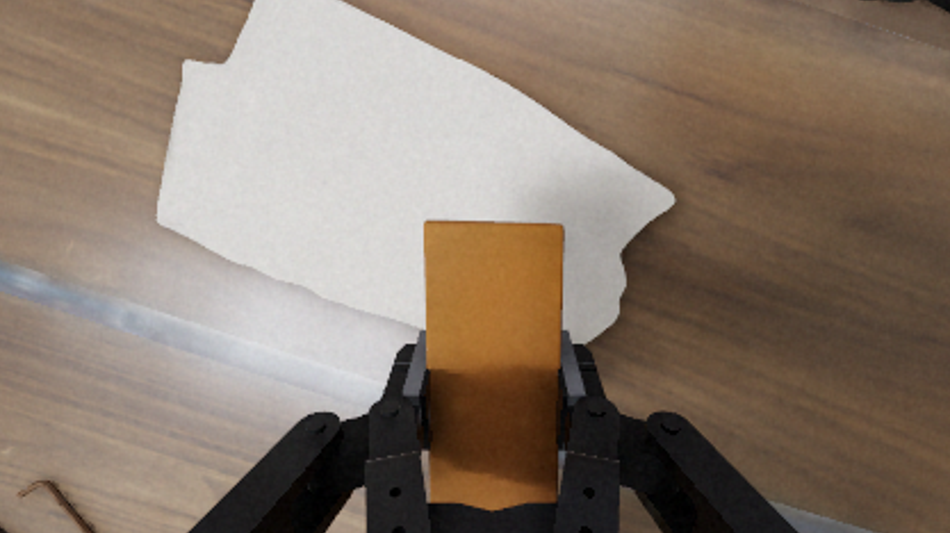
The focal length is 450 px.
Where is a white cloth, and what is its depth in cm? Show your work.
Pixel: (301, 115)
Endpoints: (344, 302), (464, 61)
Size in pixels = √((464 − 344)² + (302 − 61)²) = 269 px
True size ≈ 14.3 cm
Depth = focal length × true size ÷ size in pixels = 450 × 14.3 ÷ 269 = 23.9 cm
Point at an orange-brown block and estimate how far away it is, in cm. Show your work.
Pixel: (513, 335)
Endpoints: (426, 364), (559, 364)
Size in pixels = 559 − 426 = 133 px
True size ≈ 4.1 cm
Depth = focal length × true size ÷ size in pixels = 450 × 4.1 ÷ 133 = 13.9 cm
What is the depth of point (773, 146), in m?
0.23
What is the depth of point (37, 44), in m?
0.24
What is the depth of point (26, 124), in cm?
24.8
